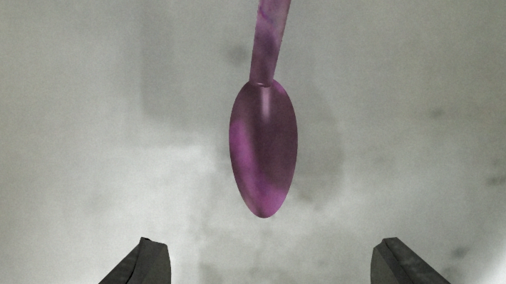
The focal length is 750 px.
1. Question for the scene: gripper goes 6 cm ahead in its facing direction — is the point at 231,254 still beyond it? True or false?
False
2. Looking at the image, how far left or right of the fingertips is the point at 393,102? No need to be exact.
4 cm to the right
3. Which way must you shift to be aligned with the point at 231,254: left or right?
Left
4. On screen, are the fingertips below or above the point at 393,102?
Below
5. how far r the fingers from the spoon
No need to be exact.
About 6 cm
